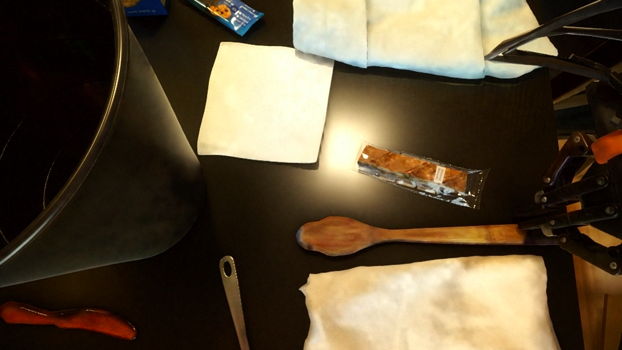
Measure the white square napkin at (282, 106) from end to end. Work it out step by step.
Physical size ≈ 16.3 cm
Endpoints: (207, 95), (326, 113)
Size in the image = sqrt((326 - 207)^2 + (113 - 95)^2) = 120 px
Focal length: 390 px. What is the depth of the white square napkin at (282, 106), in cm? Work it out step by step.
Distance from the camera = focal length * physical size / size in the image = 390 * 16.3 / 120 = 53.0 cm
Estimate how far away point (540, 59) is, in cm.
23.6
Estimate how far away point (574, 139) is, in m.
0.357
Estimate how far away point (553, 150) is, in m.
0.453
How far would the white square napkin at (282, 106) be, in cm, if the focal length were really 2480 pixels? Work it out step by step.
Distance from the camera = focal length * physical size / size in the image = 2480 * 16.3 / 120 = 336.9 cm
